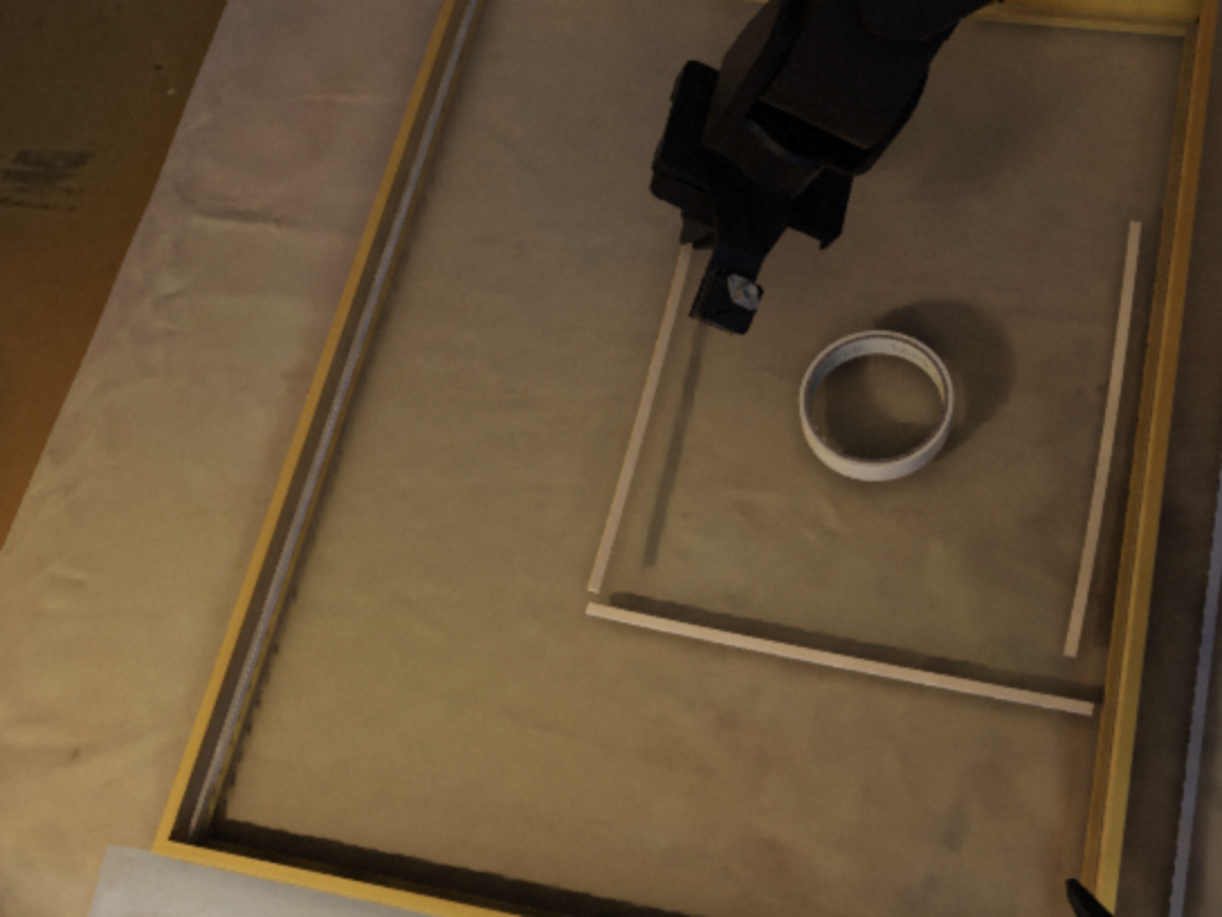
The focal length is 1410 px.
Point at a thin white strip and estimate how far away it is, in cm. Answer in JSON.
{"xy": [1182, 839], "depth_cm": 66.8}
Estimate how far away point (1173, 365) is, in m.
0.73
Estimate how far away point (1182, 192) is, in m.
0.77
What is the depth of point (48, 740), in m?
0.77
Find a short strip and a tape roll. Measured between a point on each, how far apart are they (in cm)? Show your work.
Short strip: at (1106, 448), depth ≈ 73.5 cm
Tape roll: at (935, 443), depth ≈ 73.6 cm
Difference in the image plane ≈ 8.9 cm
Depth difference = 73.6 − 73.5 = 0.1 cm
Total distance = √(difference in the image plane² + depth difference²) = √(8.9² + 0.1²) = 8.9 cm
